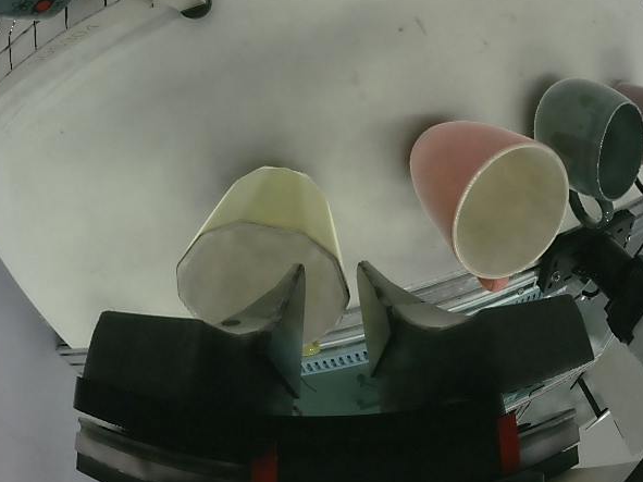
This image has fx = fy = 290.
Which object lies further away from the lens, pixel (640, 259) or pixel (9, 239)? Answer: pixel (9, 239)
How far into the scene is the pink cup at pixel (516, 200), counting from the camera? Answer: 0.169 m
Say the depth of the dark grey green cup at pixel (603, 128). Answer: 0.113 m
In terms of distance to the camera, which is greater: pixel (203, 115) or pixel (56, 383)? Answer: pixel (56, 383)
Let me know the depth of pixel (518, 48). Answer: 0.161 m
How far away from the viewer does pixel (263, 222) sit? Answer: 0.112 m
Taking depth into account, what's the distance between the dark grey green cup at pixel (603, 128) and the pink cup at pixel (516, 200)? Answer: 0.087 m
